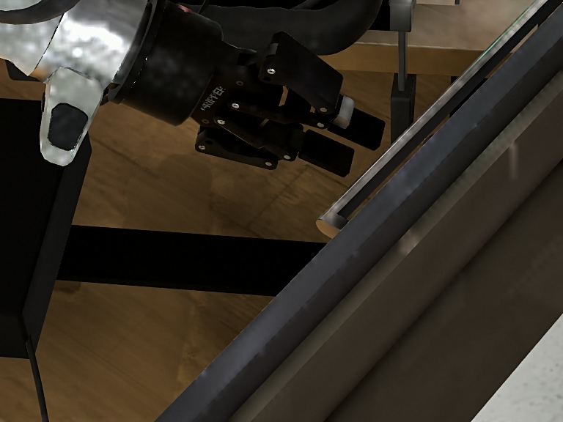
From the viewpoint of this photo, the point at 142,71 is 1.02 meters away.
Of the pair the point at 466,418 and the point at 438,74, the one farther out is the point at 438,74.
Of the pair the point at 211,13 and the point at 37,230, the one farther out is the point at 37,230.
